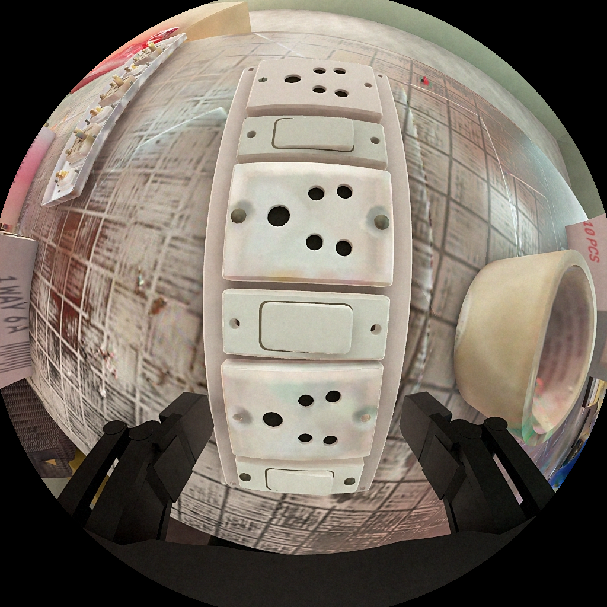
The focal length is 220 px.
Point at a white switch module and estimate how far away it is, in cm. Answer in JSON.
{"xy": [332, 323], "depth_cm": 6.6}
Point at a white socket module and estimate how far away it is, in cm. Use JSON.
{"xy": [331, 419], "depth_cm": 7.0}
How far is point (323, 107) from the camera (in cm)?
6.1
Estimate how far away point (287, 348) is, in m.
0.068
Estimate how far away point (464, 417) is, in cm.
9.3
